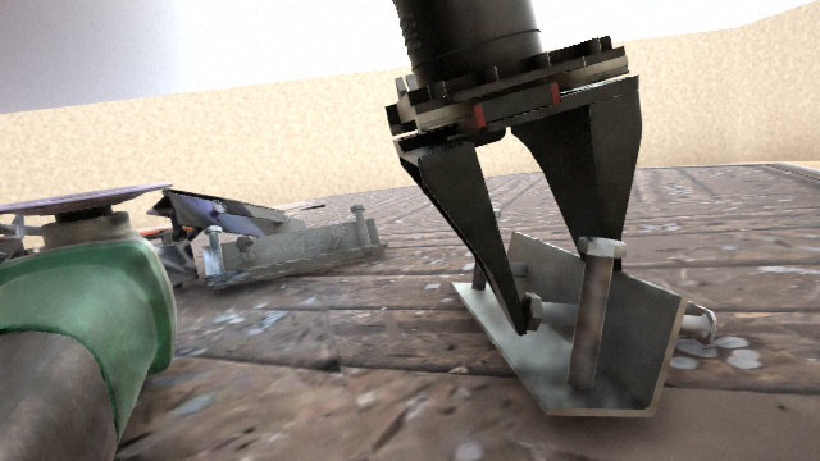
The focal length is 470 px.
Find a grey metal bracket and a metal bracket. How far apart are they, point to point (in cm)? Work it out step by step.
Grey metal bracket: pixel (237, 261), depth ≈ 43.9 cm
Metal bracket: pixel (610, 318), depth ≈ 17.5 cm
Difference in the image plane ≈ 23.5 cm
Depth difference = 43.9 - 17.5 = 26.4 cm
Total distance = √(difference in the image plane² + depth difference²) = √(23.5² + 26.4²) = 35.3 cm
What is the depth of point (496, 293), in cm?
19.6
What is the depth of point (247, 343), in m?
0.281
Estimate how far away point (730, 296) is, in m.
0.247
